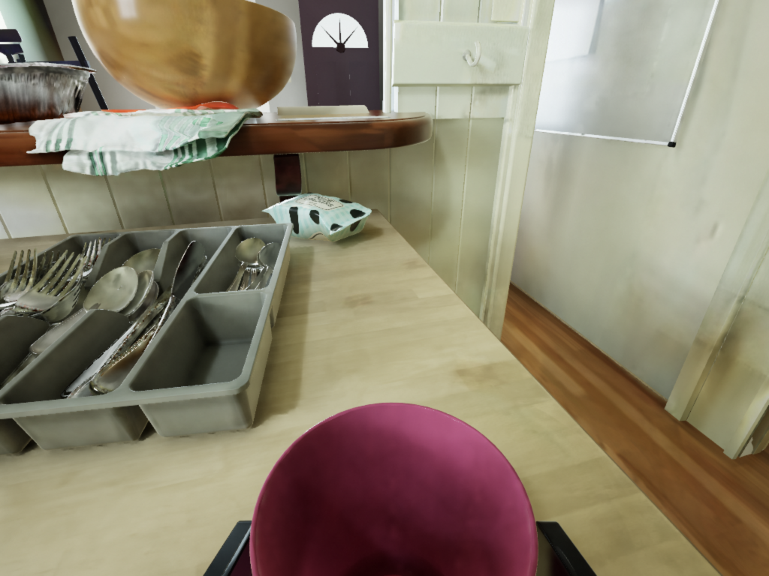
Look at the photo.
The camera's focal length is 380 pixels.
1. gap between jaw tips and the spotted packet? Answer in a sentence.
The separation between the fingertips and the spotted packet measures 43.1 cm.
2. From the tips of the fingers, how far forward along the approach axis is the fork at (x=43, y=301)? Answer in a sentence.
For the fingertips to be even with the fork at (x=43, y=301), the arm must advance 20.1 cm.
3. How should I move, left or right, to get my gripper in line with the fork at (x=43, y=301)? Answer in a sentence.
For alignment with the fork at (x=43, y=301), the direction of travel is left.
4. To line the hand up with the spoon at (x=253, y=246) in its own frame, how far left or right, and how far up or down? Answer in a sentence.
The alignment correction needed for the spoon at (x=253, y=246) in gripper coordinates is 16.6 cm left and 13.0 cm up.
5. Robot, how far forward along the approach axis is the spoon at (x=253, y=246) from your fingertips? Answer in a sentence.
Along the tool axis, the spoon at (x=253, y=246) sits beyond the tool tip by 33.4 cm.
